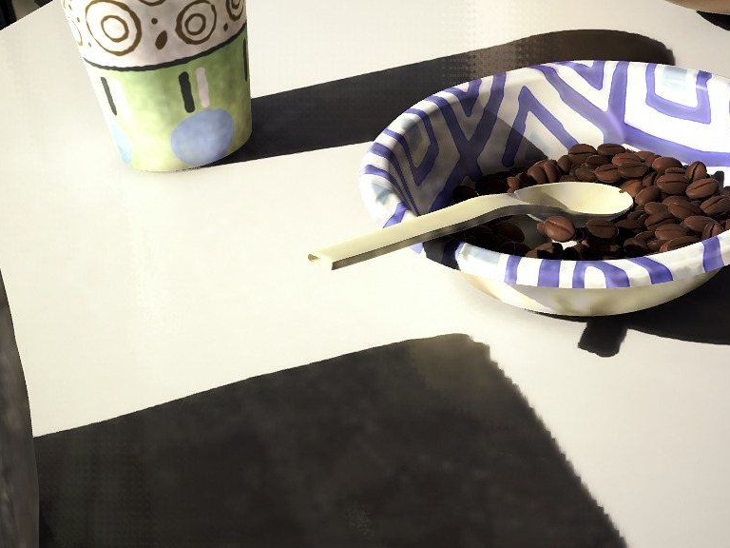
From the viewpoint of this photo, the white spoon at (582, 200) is 417mm away.
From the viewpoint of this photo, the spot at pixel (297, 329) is 378mm away.
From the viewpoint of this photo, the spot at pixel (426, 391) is 345mm away.
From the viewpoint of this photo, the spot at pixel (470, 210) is 357mm away.
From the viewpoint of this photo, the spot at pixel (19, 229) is 455mm away.
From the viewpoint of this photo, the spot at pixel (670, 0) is 519mm away.
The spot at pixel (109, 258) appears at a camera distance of 429mm.
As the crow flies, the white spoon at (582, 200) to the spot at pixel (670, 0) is 153mm.
